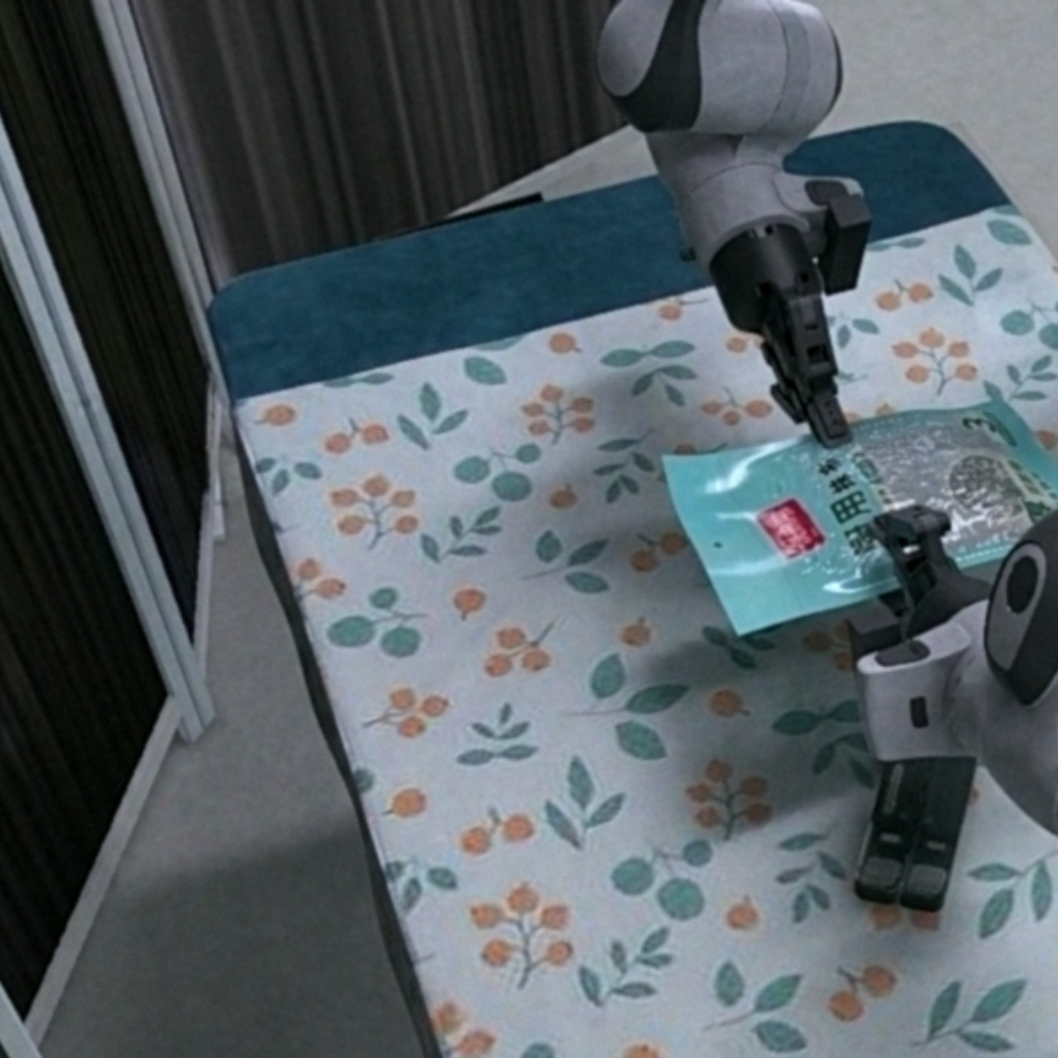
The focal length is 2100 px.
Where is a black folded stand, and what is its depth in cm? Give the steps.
Position in the image: (931, 794)
Opposite edges: (870, 817), (960, 838)
Apparent size = √((960 − 870)² + (838 − 817)²) = 92 px
Actual size ≈ 6.3 cm
Depth = focal length × actual size ÷ apparent size = 2100 × 6.3 ÷ 92 = 143.8 cm
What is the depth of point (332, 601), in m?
1.585
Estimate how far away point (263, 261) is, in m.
2.673
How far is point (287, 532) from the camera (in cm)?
163.5
